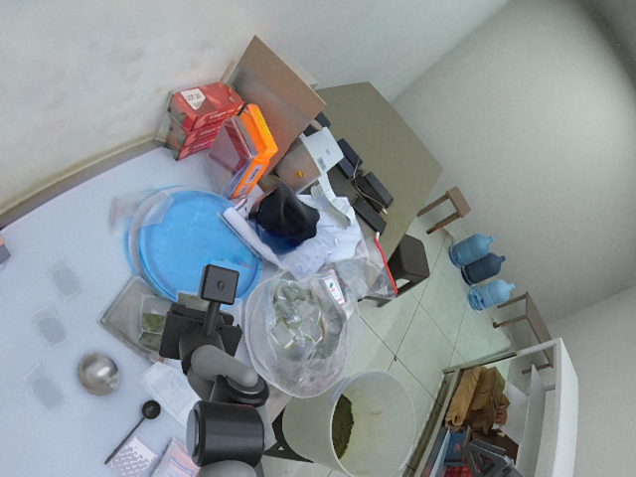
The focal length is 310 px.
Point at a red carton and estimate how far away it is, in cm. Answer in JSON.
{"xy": [177, 133], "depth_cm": 73.7}
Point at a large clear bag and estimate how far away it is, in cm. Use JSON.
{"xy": [257, 304], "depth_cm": 61.6}
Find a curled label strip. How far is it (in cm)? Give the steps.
Position in the image: (335, 210)
Opposite edges: (316, 182), (348, 225)
Span in pixels = √((348 − 316)² + (225 − 182)²) = 54 px
True span ≈ 18.2 cm
Depth = focal length × true span / span in pixels = 310 × 18.2 / 54 = 104.5 cm
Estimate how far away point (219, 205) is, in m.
0.817
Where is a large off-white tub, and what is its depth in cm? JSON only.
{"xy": [385, 443], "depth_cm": 83.7}
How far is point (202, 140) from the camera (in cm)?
82.3
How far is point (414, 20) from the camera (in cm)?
134.6
